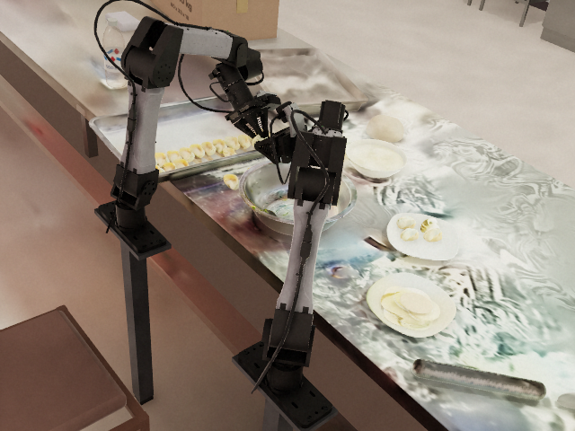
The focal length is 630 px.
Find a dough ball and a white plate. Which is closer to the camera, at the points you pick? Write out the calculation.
Dough ball: pixel (386, 132), depth ≈ 198.9 cm
White plate: pixel (398, 280), depth ≈ 144.5 cm
Depths: 144.5 < 198.9
Closer: white plate
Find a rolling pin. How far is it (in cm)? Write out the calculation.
Pixel: (420, 365)
Edges: (411, 366), (546, 392)
Apparent size = √((546 - 411)² + (392 - 366)²) = 137 px
Actual size ≈ 26.0 cm
Depth = focal length × actual size / apparent size = 630 × 26.0 / 137 = 119.6 cm
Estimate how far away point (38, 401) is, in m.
1.27
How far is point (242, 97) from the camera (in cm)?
151.6
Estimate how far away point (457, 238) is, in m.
1.60
